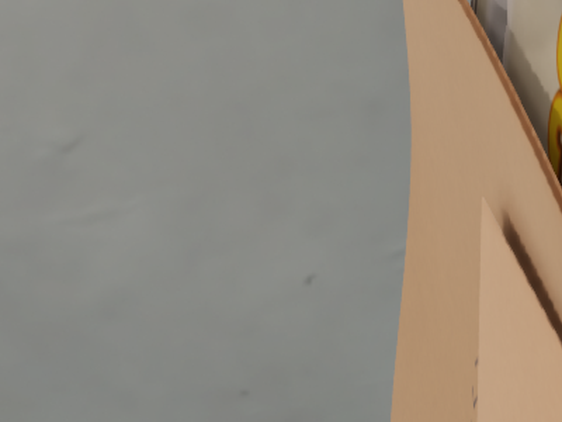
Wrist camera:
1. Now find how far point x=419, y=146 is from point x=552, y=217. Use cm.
24.7
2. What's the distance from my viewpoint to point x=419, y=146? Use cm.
56.3
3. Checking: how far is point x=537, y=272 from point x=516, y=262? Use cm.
0.7
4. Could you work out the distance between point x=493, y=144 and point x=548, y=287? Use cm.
6.9
